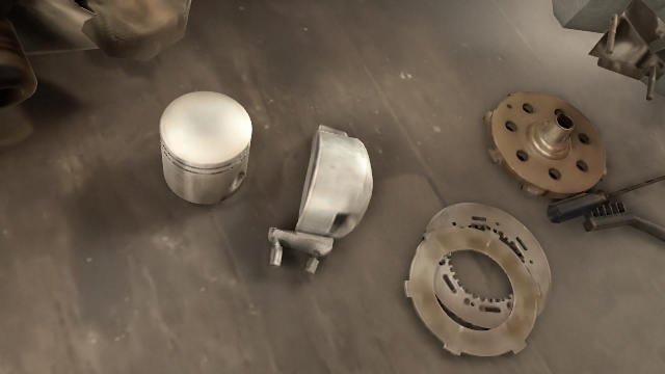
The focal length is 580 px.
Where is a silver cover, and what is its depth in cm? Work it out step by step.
Location: (339, 205)
Edge pixels: (303, 251), (355, 138)
Apparent span = sqrt((355 - 303)**2 + (251 - 138)**2) = 124 px
True span ~ 8.8 cm
Distance from the camera = focal length * true span / apparent span = 580 * 8.8 / 124 = 41.2 cm
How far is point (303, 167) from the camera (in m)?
0.44
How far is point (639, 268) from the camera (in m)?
0.46
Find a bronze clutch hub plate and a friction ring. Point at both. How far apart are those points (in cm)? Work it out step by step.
Bronze clutch hub plate: pixel (551, 132), depth ~ 47.4 cm
Friction ring: pixel (427, 252), depth ~ 41.9 cm
Gap in the image plane ~ 14.3 cm
Depth gap = 47.4 - 41.9 = 5.5 cm
Straight-line distance = sqrt(gap in the image plane**2 + depth gap**2) = sqrt(14.3**2 + 5.5**2) = 15.3 cm
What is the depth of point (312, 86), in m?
0.48
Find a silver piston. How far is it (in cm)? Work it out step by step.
Location: (207, 125)
Edge pixels: (205, 91), (205, 204)
Apparent span = 204 - 91 = 113 px
True span ~ 7.8 cm
Distance from the camera = focal length * true span / apparent span = 580 * 7.8 / 113 = 40.0 cm
